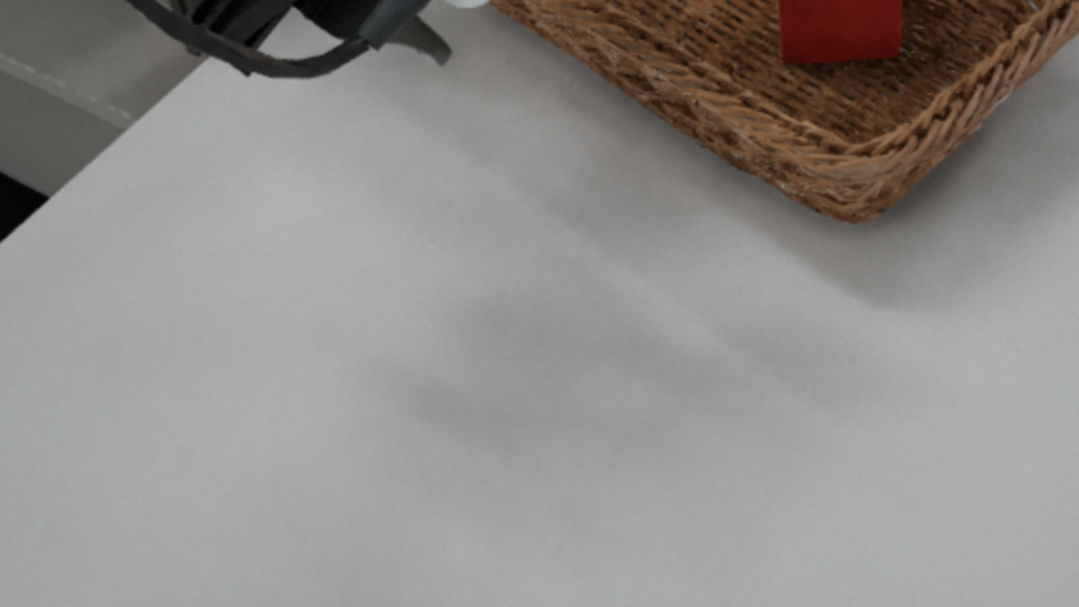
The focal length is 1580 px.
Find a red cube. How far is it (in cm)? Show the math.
Location: (858, 21)
Edge pixels: (779, 22), (900, 13)
Apparent span = √((900 − 779)² + (22 − 13)²) = 121 px
Physical span ≈ 4.9 cm
Distance from the camera = focal length × physical span ÷ apparent span = 1580 × 4.9 ÷ 121 = 64.0 cm
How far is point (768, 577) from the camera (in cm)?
53.0
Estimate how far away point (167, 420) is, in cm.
58.8
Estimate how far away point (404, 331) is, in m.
0.610
